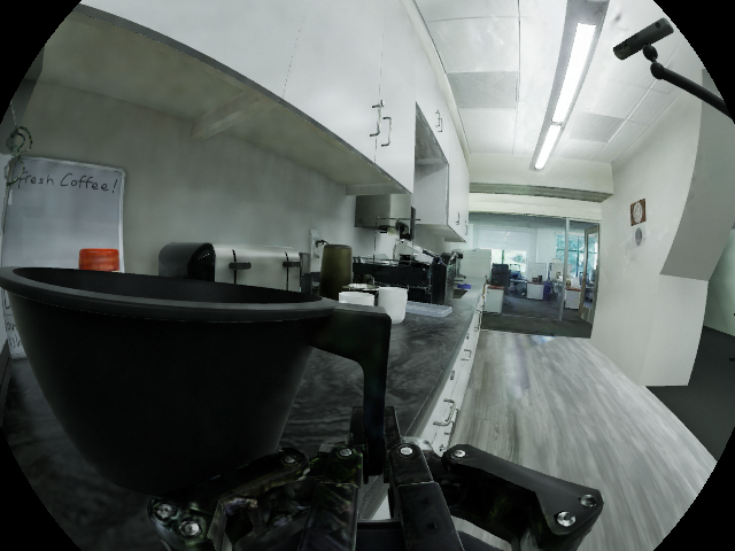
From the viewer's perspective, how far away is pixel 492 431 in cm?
144.4

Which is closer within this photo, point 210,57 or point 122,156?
point 210,57

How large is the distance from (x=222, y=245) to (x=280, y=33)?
16.58 inches

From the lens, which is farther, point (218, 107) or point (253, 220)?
point (253, 220)

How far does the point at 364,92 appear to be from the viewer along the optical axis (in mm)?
666

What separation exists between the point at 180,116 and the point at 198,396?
28.82 inches

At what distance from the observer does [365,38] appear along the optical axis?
0.628m

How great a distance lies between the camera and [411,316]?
838 mm

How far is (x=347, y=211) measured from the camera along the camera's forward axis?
4.217 ft

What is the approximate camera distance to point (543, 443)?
121.8cm

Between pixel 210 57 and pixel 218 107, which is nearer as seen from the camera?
pixel 210 57

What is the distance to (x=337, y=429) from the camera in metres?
0.248

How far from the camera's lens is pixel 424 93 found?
48.46 inches

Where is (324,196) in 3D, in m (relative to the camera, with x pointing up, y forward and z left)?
(0.330, 1.105, 0.180)

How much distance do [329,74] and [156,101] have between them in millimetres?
406

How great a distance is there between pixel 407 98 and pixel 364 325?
118.8cm

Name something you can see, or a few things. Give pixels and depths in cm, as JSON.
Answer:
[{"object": "cabinet door", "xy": [348, 71], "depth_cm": 57.9}, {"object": "black tapered container", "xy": [198, 382], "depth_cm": 5.9}]

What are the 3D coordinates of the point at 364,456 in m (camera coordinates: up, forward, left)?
(-0.070, 0.090, 0.001)
